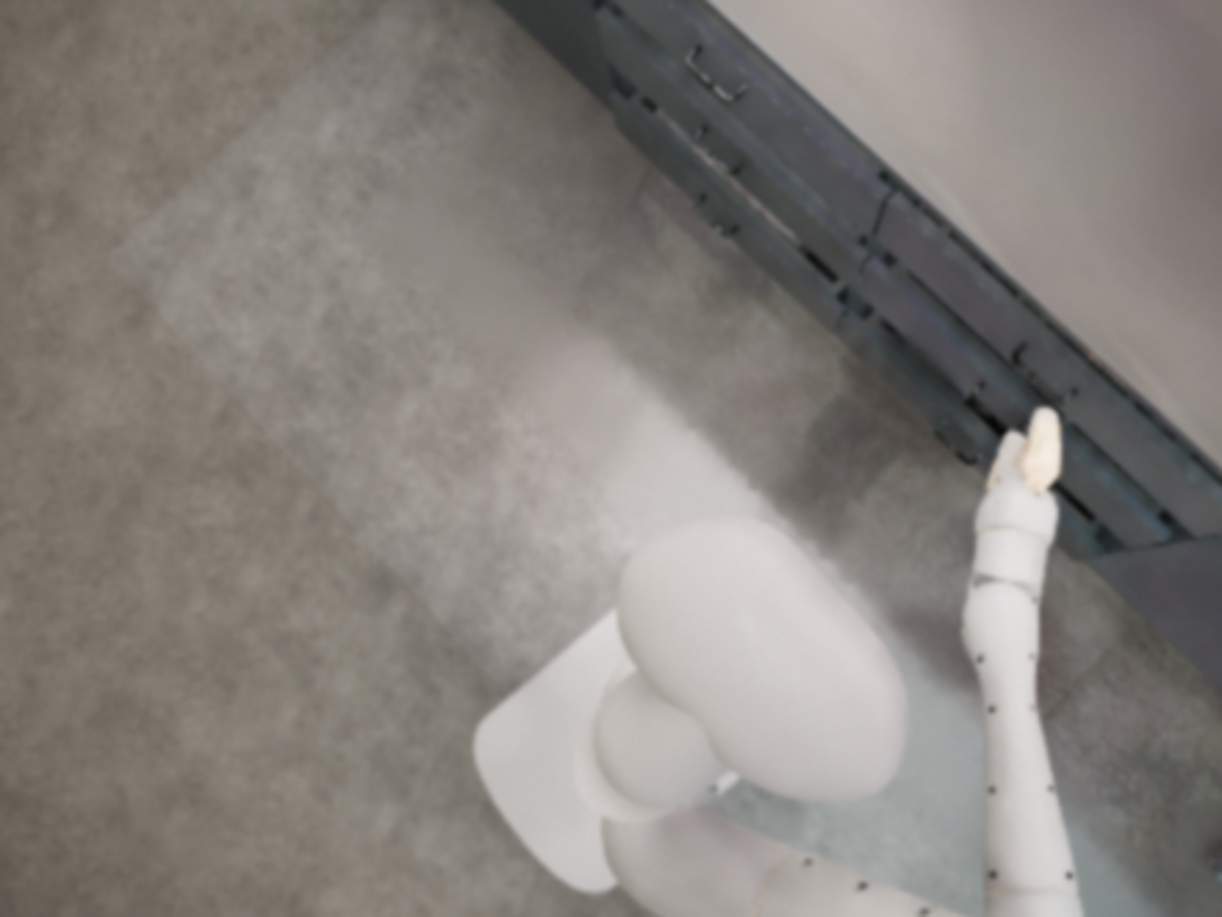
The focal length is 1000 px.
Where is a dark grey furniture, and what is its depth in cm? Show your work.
Pixel: (802, 286)
Endpoints: (608, 94), (844, 315)
Apparent size = √((844 − 608)² + (315 − 94)²) = 323 px
True size ≈ 59.9 cm
Distance = focal length × true size ÷ apparent size = 1000 × 59.9 ÷ 323 = 185.4 cm
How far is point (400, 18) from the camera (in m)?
2.17
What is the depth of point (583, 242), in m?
2.07
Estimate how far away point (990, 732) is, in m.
1.04
